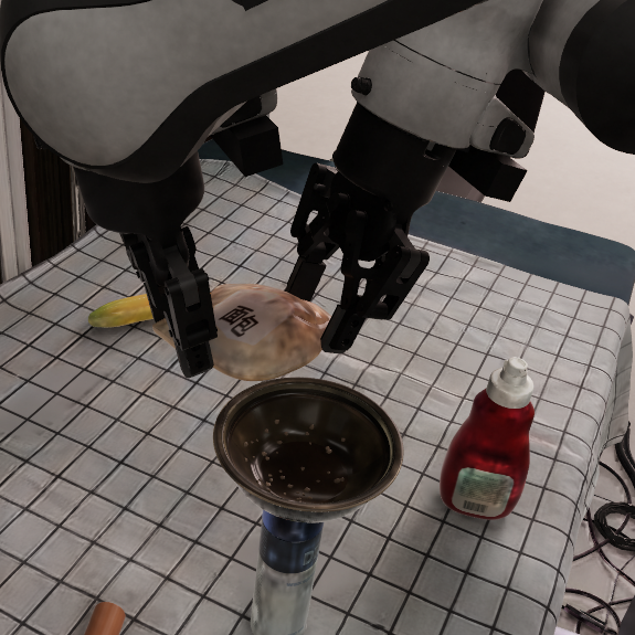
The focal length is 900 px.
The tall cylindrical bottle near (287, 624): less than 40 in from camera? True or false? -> true
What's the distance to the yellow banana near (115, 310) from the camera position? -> ~40.6 in
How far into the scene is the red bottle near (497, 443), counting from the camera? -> ~31.8 in
